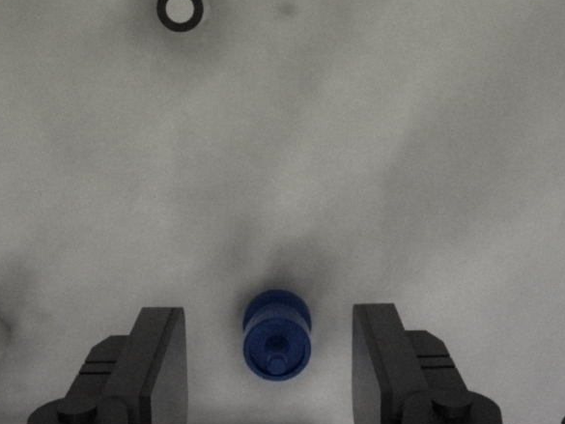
What's the z-distance of the small blue cylinder at (277, 329) from the camera?
1) 277 mm
2) 764 mm
3) 460 mm
4) 167 mm

4

Estimate, in the real 3D scene, the distance from pixel (42, 380) to the small blue cylinder at (277, 329).
1) 104 mm
2) 51 mm
3) 25 mm
4) 213 mm

2

distance from camera to pixel (114, 109)?
1) 170 mm
2) 628 mm
3) 326 mm
4) 88 mm

1

distance pixel (114, 109) and pixel (166, 180)

16 mm

Pixel (277, 65) is how far from the camera?
1) 576 mm
2) 253 mm
3) 382 mm
4) 168 mm

4

